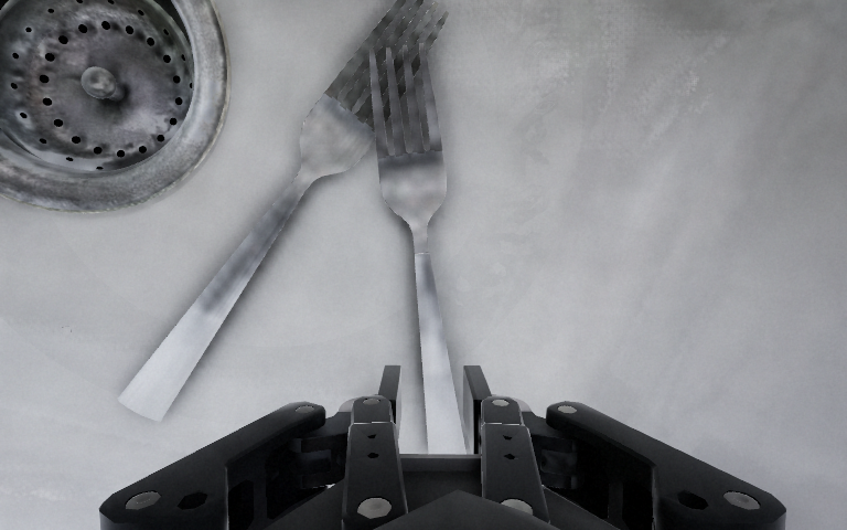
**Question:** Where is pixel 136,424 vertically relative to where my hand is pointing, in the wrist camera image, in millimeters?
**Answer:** down 21 mm

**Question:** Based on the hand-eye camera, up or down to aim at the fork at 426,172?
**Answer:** up

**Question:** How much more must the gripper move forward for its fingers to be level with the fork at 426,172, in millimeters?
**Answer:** 16 mm

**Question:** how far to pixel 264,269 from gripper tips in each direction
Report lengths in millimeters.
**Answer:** left 72 mm, up 47 mm, forward 15 mm

